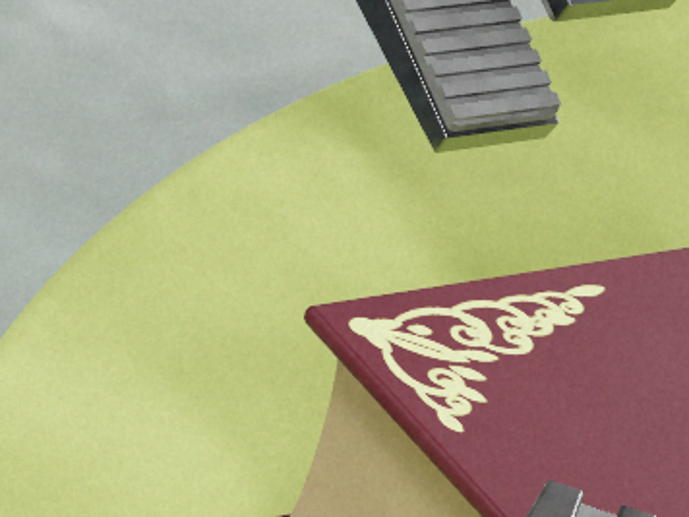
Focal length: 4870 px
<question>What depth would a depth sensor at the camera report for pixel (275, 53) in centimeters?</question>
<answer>232.9 cm.</answer>
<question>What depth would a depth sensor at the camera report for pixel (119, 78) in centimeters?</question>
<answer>227.4 cm.</answer>
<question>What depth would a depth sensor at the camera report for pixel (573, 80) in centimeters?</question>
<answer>89.1 cm.</answer>
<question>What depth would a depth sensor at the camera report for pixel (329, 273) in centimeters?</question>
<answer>81.6 cm.</answer>
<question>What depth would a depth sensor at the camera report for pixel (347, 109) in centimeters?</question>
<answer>86.3 cm.</answer>
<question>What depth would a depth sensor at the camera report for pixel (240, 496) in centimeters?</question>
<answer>75.6 cm.</answer>
